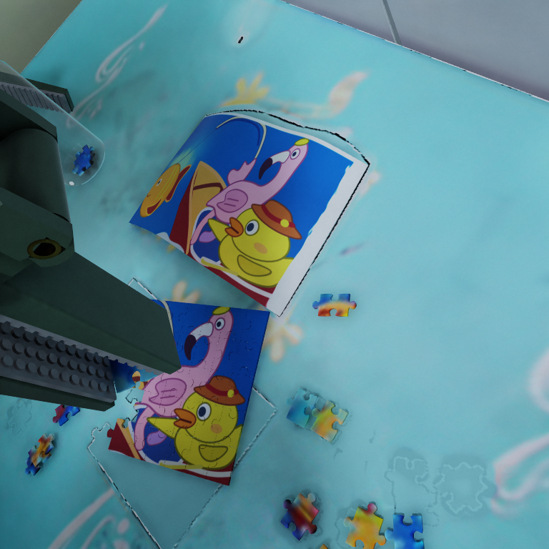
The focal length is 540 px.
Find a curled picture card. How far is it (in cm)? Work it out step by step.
Position in the image: (244, 165)
Opposite edges: (205, 267), (290, 130)
Apparent size = sqrt((290 - 205)**2 + (267 - 130)**2) = 161 px
Actual size ~ 10.8 cm
Distance = focal length * actual size / apparent size = 540 * 10.8 / 161 = 36.2 cm
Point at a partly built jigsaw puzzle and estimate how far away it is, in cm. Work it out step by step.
Position in the image: (229, 369)
Opposite edges: (166, 467), (204, 304)
Apparent size = sqrt((204 - 166)**2 + (467 - 304)**2) = 167 px
Actual size ~ 10.1 cm
Distance = focal length * actual size / apparent size = 540 * 10.1 / 167 = 32.7 cm
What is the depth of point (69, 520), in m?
0.335
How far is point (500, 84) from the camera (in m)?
0.315
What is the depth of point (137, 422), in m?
0.337
